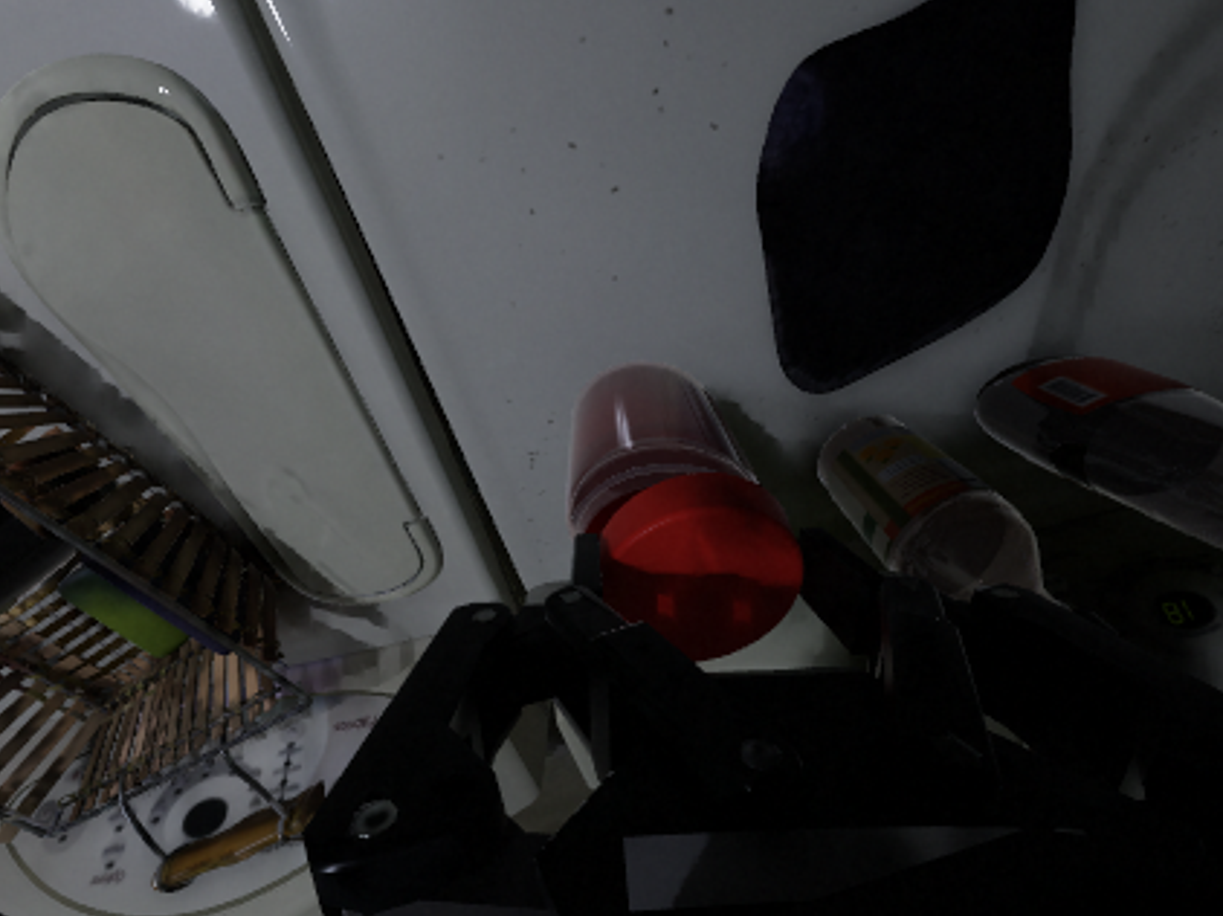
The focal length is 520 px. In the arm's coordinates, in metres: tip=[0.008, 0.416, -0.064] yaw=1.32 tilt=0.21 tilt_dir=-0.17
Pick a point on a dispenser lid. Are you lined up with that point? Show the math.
Dispenser lid: at (114, 213)
Where the gripper would land: (679, 510)
Gap right in the image ≈ -0.260 m
Gap up in the image ≈ 0.087 m
Image right, in the arm's axes = (cos(yaw), sin(yaw)) = (cos(1.32), sin(1.32)) = (0.248, 0.969)
Image up, in the arm's axes = (-sin(yaw), cos(yaw)) = (-0.969, 0.248)
Move = gap right · image right + gap up · image up = -0.260 · (0.248, 0.969) + 0.087 · (-0.969, 0.248) = (-0.149, -0.230) m
Target = tip + move = (0.008, 0.416) + (-0.149, -0.230) = (-0.141, 0.186) m
Length of the move = √((-0.149)² + (-0.230)²) = 0.274 m
Lined up (within 0.02 m)? 0.274 ≥ 0.02, so no
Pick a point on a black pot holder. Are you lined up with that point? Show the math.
Black pot holder: at (859, 140)
Where the gripper would land: (679, 510)
Gap right in the image ≈ 0.116 m
Gap up in the image ≈ 0.122 m
Image right, in the arm's axes = (cos(yaw), sin(yaw)) = (cos(1.32), sin(1.32)) = (0.248, 0.969)
Image up, in the arm's axes = (-sin(yaw), cos(yaw)) = (-0.969, 0.248)
Move = gap right · image right + gap up · image up = 0.116 · (0.248, 0.969) + 0.122 · (-0.969, 0.248) = (-0.089, 0.143) m
Target = tip + move = (0.008, 0.416) + (-0.089, 0.143) = (-0.081, 0.559) m
Length of the move = √((-0.089)² + 0.143²) = 0.168 m
Lined up (within 0.02 m)? 0.168 ≥ 0.02, so no
